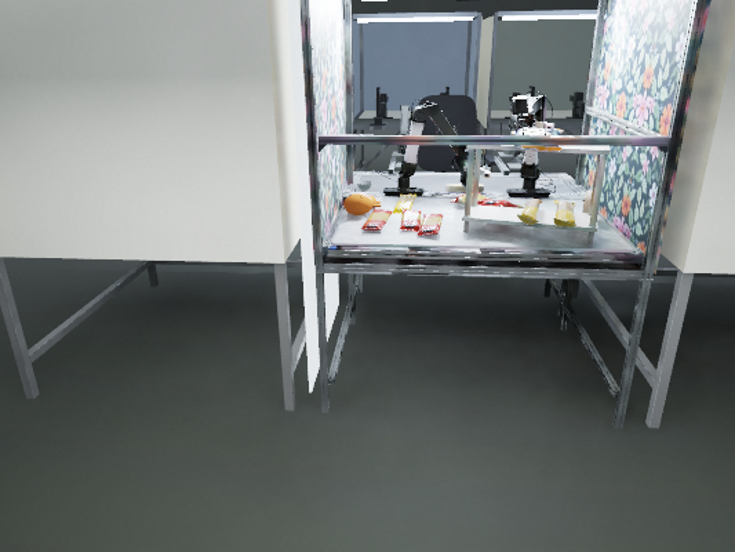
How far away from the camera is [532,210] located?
2.170 m

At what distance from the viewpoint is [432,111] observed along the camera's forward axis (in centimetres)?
263.7

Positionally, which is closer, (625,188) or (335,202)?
(625,188)

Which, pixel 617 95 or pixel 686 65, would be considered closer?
pixel 686 65

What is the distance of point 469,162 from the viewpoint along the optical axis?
7.046 feet

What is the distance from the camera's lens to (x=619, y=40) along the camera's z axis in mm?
2495

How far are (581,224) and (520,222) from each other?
0.723 ft

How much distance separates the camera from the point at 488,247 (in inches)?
82.85

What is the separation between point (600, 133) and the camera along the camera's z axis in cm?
271.1

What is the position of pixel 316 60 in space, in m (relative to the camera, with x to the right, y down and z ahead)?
(-0.189, -0.801, 2.087)

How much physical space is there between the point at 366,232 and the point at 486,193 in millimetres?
857

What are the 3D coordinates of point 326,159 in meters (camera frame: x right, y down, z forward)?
(-0.177, -0.500, 2.412)

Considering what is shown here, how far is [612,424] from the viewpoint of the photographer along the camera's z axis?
7.644 ft

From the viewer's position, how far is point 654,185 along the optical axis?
2.080 metres

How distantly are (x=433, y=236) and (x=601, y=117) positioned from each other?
105.3cm

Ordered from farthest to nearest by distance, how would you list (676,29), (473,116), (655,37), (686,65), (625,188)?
1. (473,116)
2. (625,188)
3. (655,37)
4. (676,29)
5. (686,65)

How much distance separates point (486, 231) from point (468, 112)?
7.262ft

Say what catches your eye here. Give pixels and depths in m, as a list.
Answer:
- orange plush toy (357, 202): 2.441 m
